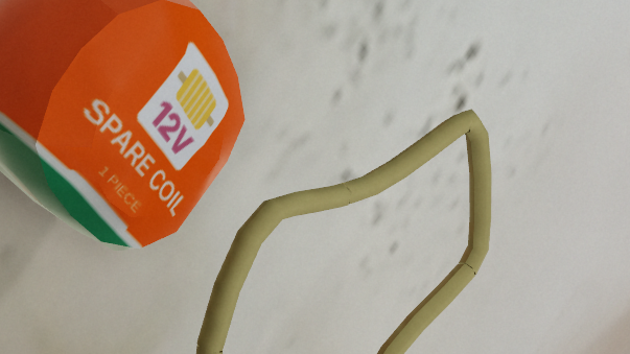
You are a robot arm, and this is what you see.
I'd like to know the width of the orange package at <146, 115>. 35 mm
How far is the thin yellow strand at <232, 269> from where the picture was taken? 89 mm
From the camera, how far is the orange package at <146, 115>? 134 mm
